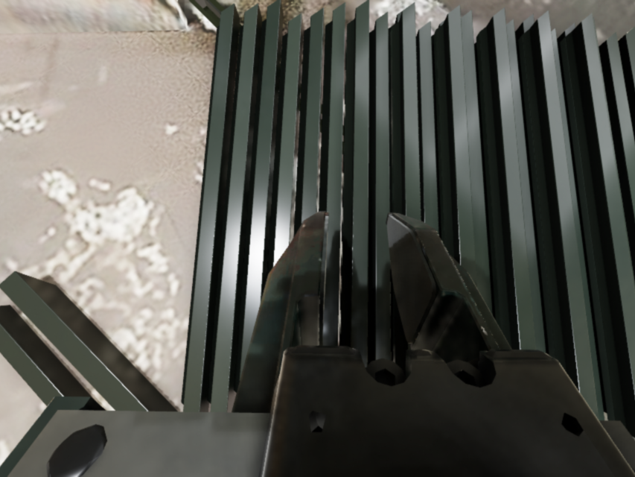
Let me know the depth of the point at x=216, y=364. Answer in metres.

0.128 metres

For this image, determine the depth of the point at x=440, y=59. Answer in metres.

0.143 metres

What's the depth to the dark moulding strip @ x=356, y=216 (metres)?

0.125 metres

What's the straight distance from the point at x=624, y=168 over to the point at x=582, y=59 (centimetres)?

6.9 centimetres

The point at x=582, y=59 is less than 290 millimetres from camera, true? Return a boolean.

true

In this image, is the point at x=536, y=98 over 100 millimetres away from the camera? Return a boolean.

true

